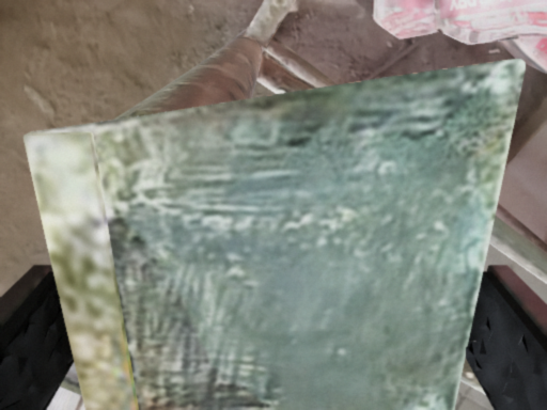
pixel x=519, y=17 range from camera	84.6 cm.
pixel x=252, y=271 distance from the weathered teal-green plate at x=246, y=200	1.6 cm.
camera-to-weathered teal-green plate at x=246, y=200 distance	8.7 cm.
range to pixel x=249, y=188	8.6 cm.
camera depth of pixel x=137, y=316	9.7 cm.
